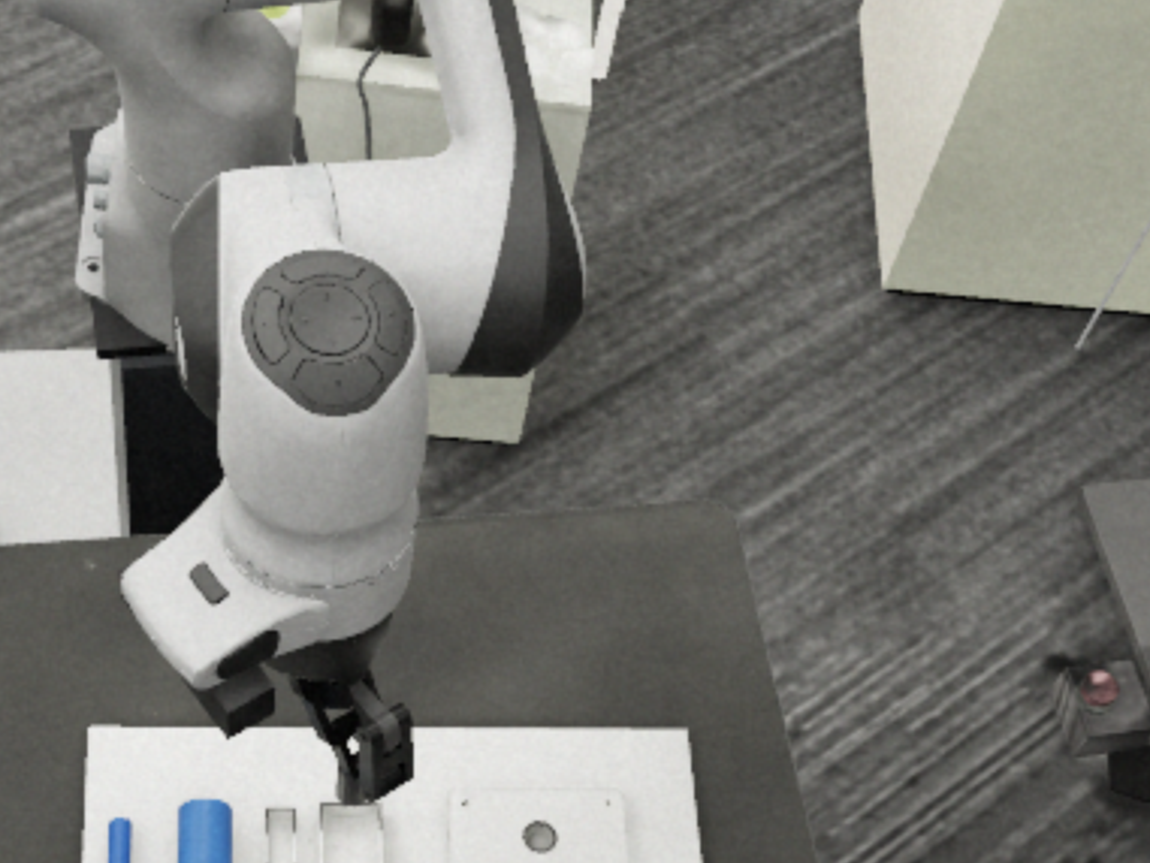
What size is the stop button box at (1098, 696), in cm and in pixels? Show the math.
Actual size ≈ 9.6 cm
Opposite edges: (1088, 664), (1117, 750)
Apparent size = √((1117 - 1088)² + (750 - 664)²) = 91 px
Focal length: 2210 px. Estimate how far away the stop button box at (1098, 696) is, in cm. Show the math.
Distance = focal length × actual size / apparent size = 2210 × 9.6 / 91 = 233.1 cm
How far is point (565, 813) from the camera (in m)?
1.389
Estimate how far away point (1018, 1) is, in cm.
221.3
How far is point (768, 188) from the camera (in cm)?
269.0
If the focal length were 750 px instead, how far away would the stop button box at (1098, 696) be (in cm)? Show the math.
Distance = focal length × actual size / apparent size = 750 × 9.6 / 91 = 79.1 cm
